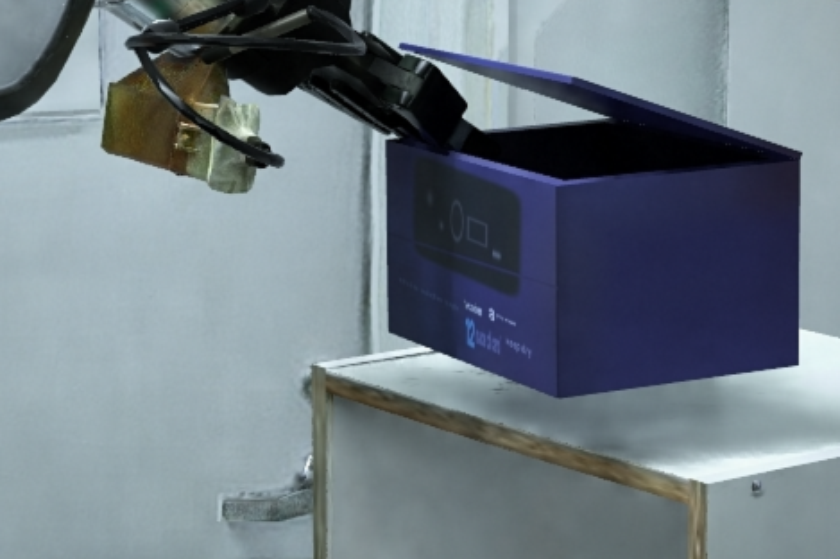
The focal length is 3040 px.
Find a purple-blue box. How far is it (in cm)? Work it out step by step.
Location: (667, 212)
Edge pixels: (387, 202), (798, 282)
Size in pixels = √((798 − 387)² + (282 − 202)²) = 419 px
True size ≈ 21.9 cm
Distance = focal length × true size ÷ size in pixels = 3040 × 21.9 ÷ 419 = 158.9 cm
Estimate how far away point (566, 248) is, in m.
1.430
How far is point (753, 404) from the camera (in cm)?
157.7
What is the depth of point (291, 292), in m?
2.909
